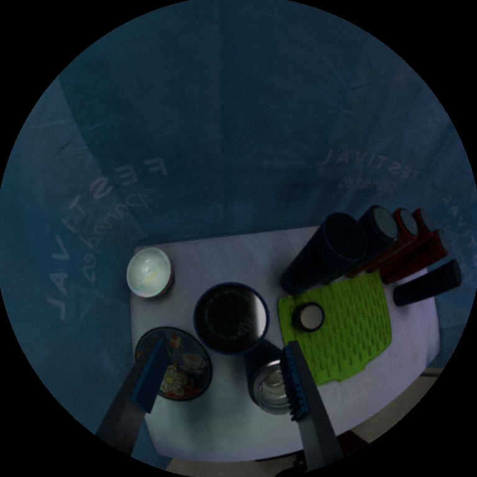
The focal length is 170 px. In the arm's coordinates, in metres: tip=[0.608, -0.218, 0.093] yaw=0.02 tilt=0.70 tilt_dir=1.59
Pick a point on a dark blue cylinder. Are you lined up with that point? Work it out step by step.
Dark blue cylinder: at (231, 327)
Going straight down, the gripper lands at: (226, 348)
Gap right in the image ~ 0.004 m
Gap up in the image ~ 0.018 m
Image right, in the arm's axes = (cos(yaw), sin(yaw)) = (cos(0.02), sin(0.02)) = (1.000, 0.020)
Image up, in the arm's axes = (-sin(yaw), cos(yaw)) = (-0.020, 1.000)
Move = gap right * image right + gap up * image up = 0.004 * (1.000, 0.020) + 0.018 * (-0.020, 1.000) = (0.004, 0.018) m
Goal = tip + move = (0.608, -0.218) + (0.004, 0.018) = (0.612, -0.200) m
Distance to move = sqrt(0.004**2 + 0.018**2) = 0.018 m
Lined up (within 0.02 m)? 0.018 < 0.02, so yes
